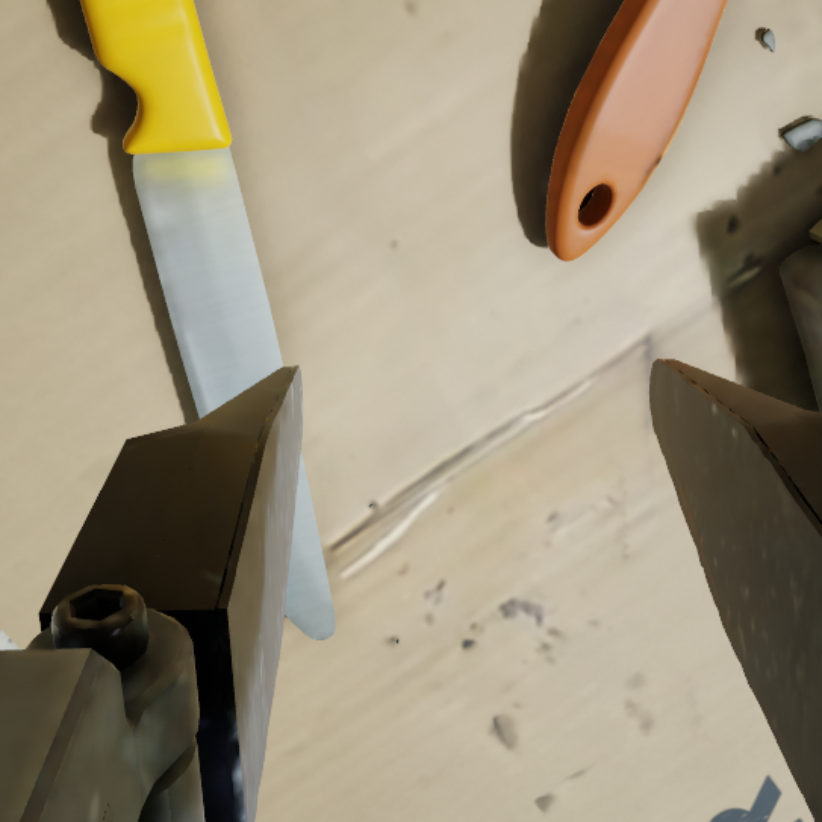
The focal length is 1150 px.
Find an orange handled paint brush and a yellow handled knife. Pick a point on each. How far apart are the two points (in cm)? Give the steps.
Orange handled paint brush: pixel (642, 106), depth ≈ 24.3 cm
Yellow handled knife: pixel (167, 135), depth ≈ 22.9 cm
Difference in the image plane ≈ 9.8 cm
Depth difference = 24.3 - 22.9 = 1.4 cm
Total distance = √(difference in the image plane² + depth difference²) = √(9.8² + 1.4²) = 9.9 cm
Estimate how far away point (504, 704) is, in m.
0.308
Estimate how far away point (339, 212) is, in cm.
25.3
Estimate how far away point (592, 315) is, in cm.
27.4
